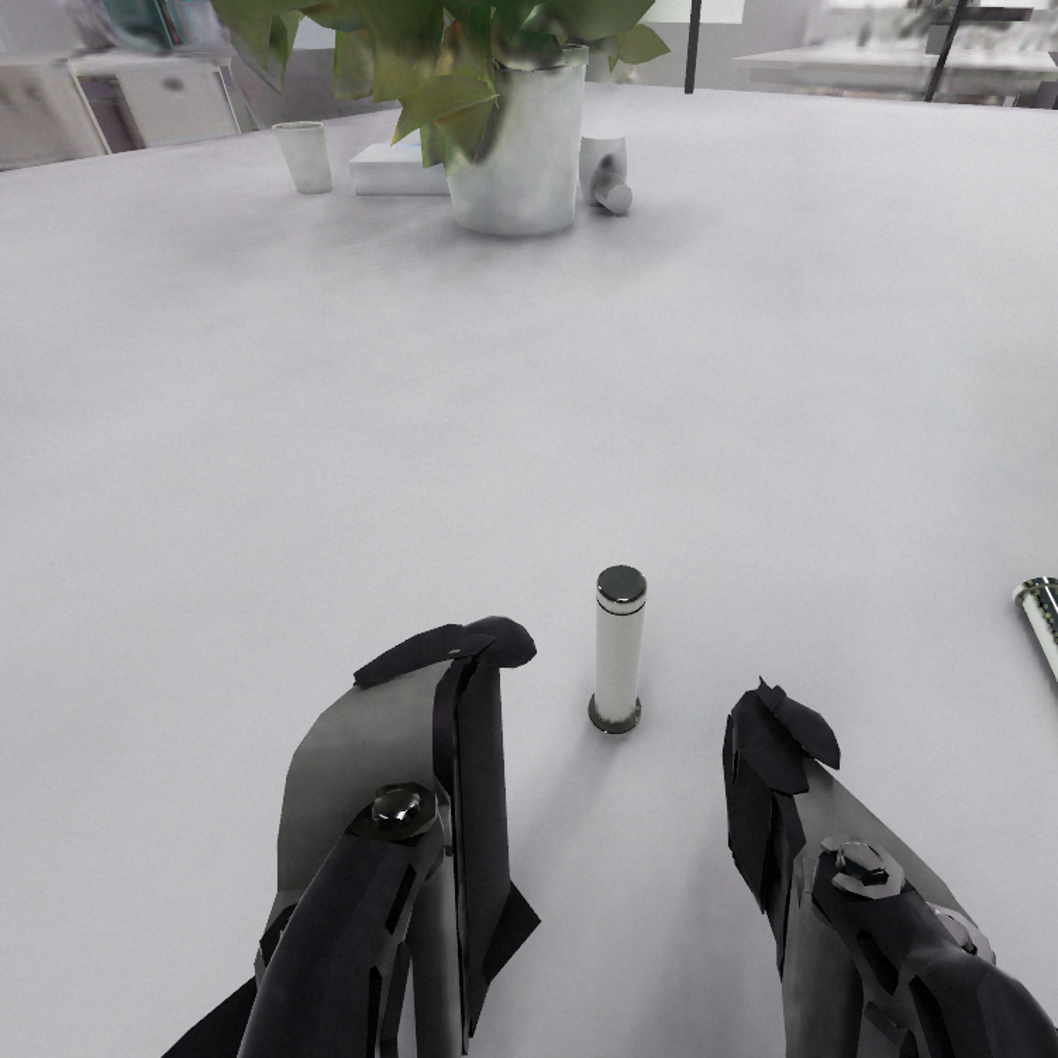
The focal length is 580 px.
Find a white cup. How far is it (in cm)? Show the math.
Position in the image: (303, 158)
Endpoints: (298, 122), (307, 194)
Size in pixels = sqrt((307 - 298)^2 + (194 - 122)^2) = 73 px
Real size: about 7.6 cm
Depth = focal length * real size / size in pixels = 580 * 7.6 / 73 = 60.4 cm
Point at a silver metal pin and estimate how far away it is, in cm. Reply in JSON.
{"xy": [626, 624], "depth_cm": 13.4}
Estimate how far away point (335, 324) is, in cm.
37.9
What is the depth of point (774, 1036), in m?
0.117
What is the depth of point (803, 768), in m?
0.092
